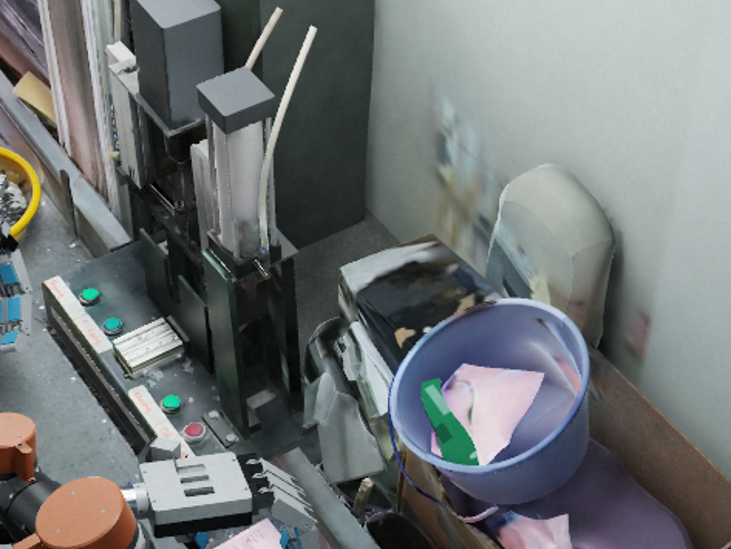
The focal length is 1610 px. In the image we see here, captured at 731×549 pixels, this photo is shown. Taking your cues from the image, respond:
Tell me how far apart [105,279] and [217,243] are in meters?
0.46

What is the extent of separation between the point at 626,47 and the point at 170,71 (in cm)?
52.0

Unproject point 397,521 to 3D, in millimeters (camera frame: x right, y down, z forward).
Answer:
(40, 306, 2001)

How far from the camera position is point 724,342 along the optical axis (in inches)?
72.83

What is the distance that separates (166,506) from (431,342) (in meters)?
0.36

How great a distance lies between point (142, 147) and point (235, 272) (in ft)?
1.12

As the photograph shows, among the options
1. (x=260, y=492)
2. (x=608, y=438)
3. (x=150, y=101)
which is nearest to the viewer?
(x=260, y=492)

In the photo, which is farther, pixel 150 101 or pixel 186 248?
pixel 186 248

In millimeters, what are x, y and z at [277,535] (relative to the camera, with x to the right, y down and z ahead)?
(-114, 338, 2088)

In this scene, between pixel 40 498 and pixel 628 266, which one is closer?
pixel 40 498

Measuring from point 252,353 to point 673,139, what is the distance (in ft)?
2.30

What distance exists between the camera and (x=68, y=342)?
2305 mm

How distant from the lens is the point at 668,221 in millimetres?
1850

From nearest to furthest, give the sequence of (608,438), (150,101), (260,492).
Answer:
(260,492)
(150,101)
(608,438)

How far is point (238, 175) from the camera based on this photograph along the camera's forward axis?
70.55 inches

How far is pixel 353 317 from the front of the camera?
210.8cm

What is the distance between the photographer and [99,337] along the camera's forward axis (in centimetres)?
222.7

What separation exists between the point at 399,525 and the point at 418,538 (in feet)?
0.10

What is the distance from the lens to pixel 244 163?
1.78 meters

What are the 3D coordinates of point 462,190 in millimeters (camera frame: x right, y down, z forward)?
(135, -116, 2243)

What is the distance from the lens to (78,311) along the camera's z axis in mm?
2262

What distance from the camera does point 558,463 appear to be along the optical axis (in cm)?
186.3

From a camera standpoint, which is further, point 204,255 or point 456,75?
point 456,75
